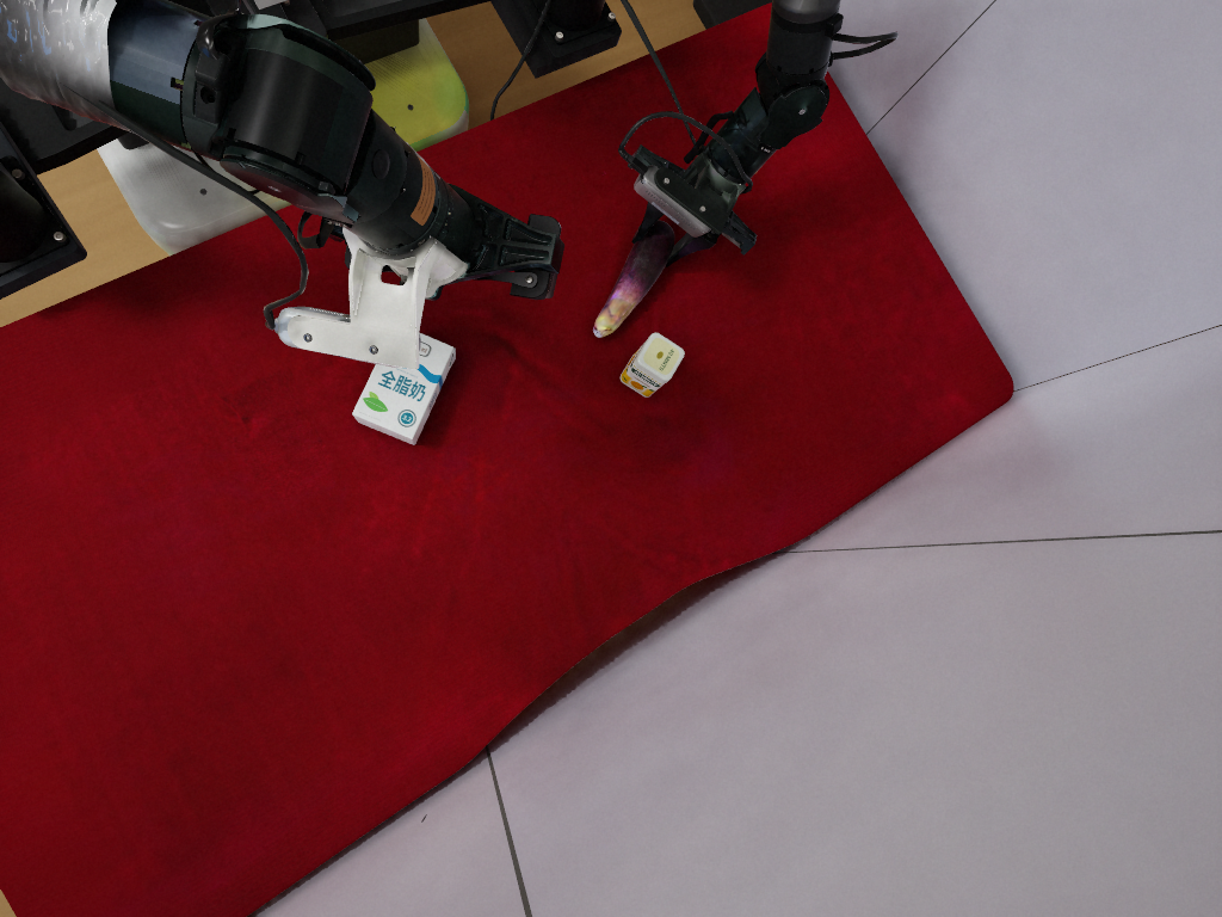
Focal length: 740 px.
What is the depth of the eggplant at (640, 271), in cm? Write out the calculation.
Physical size: about 14.7 cm
Edges: (609, 334), (665, 223)
Size in the image = sqrt((665 - 609)^2 + (334 - 223)^2) = 124 px
Distance = focal length * physical size / size in the image = 740 * 14.7 / 124 = 87.7 cm
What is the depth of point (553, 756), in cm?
66.2
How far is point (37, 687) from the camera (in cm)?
69.0
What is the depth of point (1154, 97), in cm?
69.3
